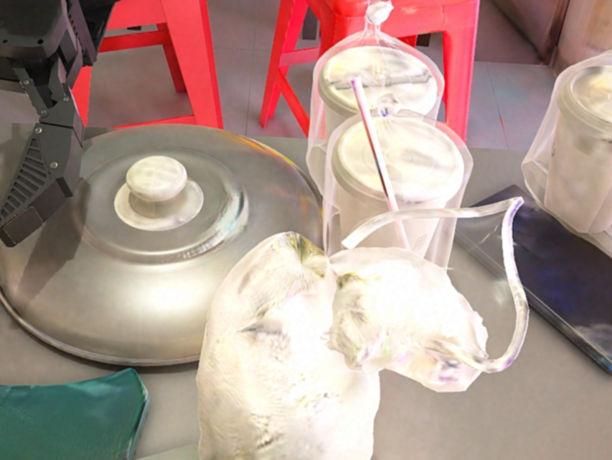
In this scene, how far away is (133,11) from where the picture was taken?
1.500 m

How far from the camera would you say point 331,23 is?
1516 mm

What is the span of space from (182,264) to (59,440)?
0.132m

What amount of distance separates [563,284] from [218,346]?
276mm

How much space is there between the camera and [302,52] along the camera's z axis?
6.140 ft

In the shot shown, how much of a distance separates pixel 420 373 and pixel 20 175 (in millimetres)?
266

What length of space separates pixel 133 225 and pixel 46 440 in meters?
0.153

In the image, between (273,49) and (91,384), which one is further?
(273,49)

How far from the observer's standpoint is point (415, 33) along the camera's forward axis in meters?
1.550

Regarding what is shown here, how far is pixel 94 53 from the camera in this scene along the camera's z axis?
63.4 cm

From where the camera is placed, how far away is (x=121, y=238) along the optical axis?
552mm

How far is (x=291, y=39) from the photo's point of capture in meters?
1.838

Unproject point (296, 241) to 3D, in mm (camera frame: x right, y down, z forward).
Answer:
(-5, 6, 427)

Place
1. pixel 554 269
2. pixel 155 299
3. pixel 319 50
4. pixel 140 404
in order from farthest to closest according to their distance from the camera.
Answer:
pixel 319 50, pixel 554 269, pixel 155 299, pixel 140 404

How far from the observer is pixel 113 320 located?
20.57 inches

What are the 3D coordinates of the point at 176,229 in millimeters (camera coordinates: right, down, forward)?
(-86, 0, 562)

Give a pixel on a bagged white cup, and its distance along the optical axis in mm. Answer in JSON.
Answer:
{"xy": [603, 122], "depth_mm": 554}

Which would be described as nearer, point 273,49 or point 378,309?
point 378,309
